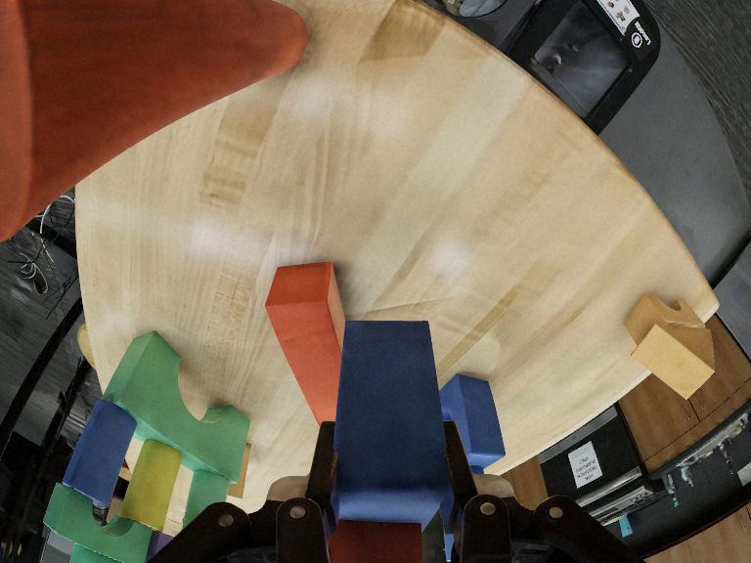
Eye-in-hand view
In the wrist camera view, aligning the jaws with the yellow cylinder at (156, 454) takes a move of 184 mm to the left and 108 mm down.
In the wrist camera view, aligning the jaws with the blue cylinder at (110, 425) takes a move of 196 mm to the left and 61 mm down.
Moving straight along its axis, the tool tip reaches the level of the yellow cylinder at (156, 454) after 69 mm.
